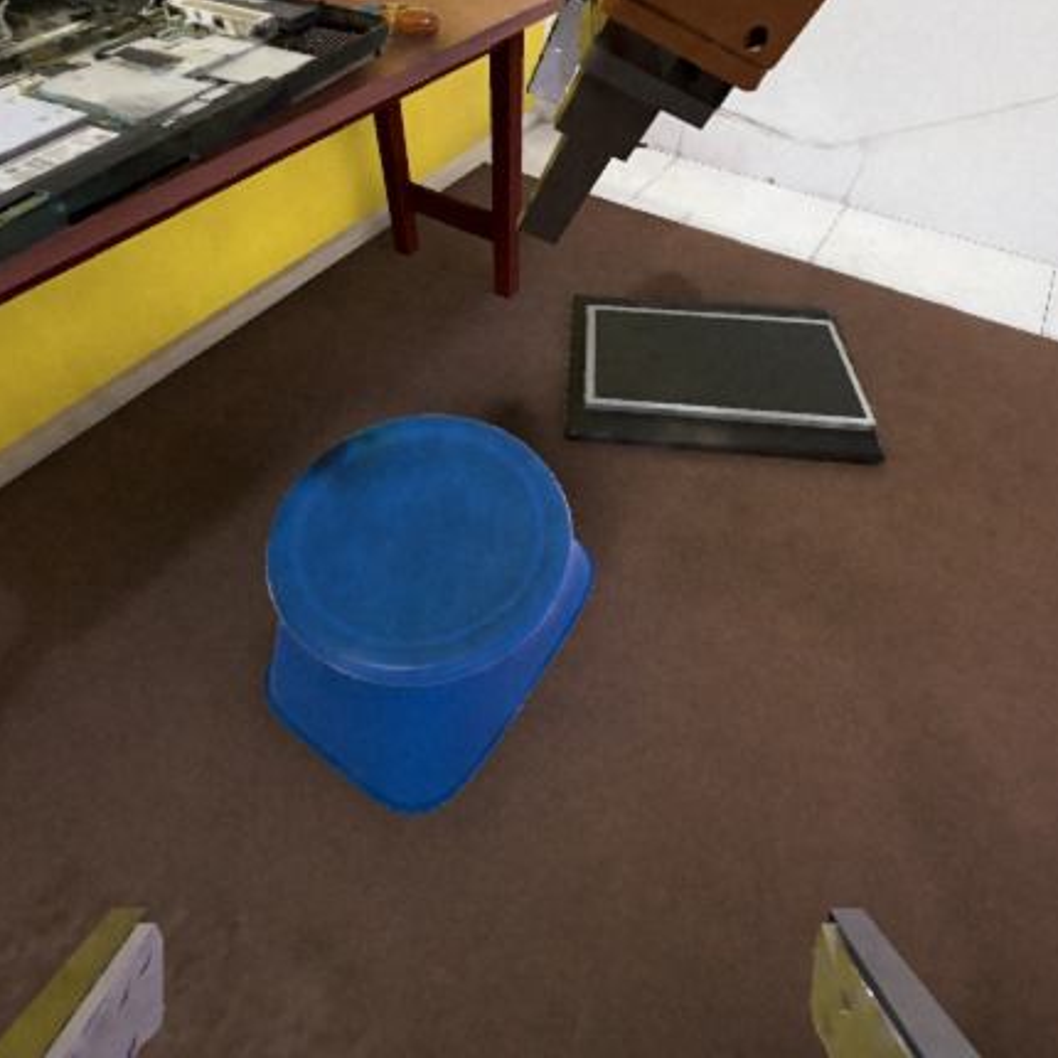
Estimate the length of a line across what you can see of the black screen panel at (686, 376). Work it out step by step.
True size ≈ 46.3 cm
Edges: (568, 369), (860, 388)
Size in the image = √((860 - 568)² + (388 - 369)²) = 293 px
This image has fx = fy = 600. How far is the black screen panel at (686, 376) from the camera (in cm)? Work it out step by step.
Depth = focal length · true size / size in the image = 600 · 46.3 / 293 = 94.8 cm
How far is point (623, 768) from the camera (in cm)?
63.7
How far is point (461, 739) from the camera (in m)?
0.576
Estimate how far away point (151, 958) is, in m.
0.075
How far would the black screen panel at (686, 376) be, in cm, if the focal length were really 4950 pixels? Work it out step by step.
Depth = focal length · true size / size in the image = 4950 · 46.3 / 293 = 782.2 cm
